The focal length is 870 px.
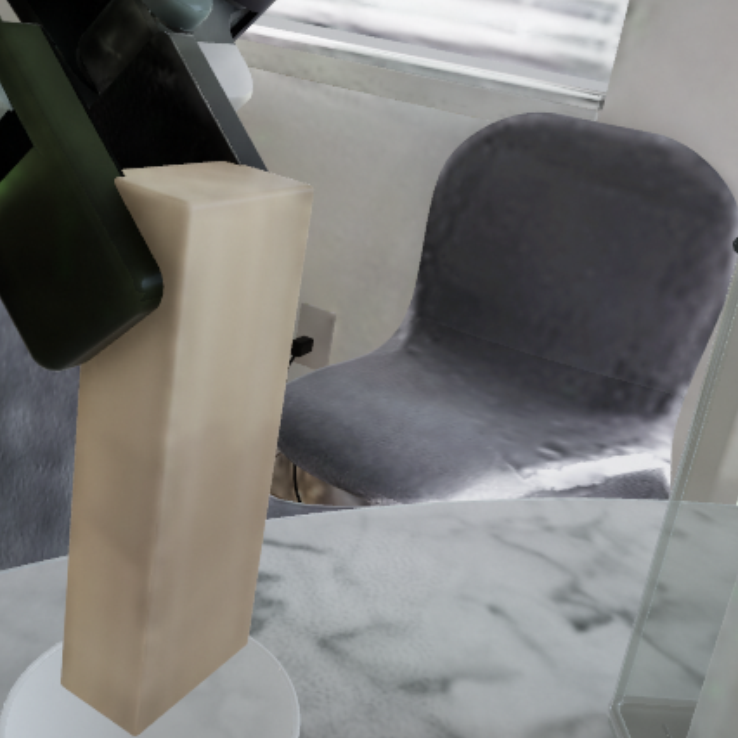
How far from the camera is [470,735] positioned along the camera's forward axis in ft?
0.704

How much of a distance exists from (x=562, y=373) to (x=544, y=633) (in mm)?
924

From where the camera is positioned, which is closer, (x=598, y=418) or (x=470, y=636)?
(x=470, y=636)

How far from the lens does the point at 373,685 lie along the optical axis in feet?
0.737

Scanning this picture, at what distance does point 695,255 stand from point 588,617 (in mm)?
934

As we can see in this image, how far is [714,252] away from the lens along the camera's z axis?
1086 mm

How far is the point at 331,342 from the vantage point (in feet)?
4.987

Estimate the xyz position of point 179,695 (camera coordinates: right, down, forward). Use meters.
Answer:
(-0.027, 0.047, 0.130)

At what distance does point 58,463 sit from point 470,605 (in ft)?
1.437

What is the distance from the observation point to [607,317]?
115.1 centimetres

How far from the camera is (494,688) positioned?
230mm

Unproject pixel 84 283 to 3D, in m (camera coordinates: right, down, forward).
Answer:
(-0.032, -0.010, 0.099)

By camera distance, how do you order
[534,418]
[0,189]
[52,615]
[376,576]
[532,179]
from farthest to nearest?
[532,179], [534,418], [376,576], [52,615], [0,189]

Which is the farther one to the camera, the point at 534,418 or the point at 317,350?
the point at 317,350

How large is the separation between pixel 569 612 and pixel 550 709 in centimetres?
4.2

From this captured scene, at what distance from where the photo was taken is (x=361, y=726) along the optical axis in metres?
0.212

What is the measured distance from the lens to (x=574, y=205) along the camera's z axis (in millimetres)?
1159
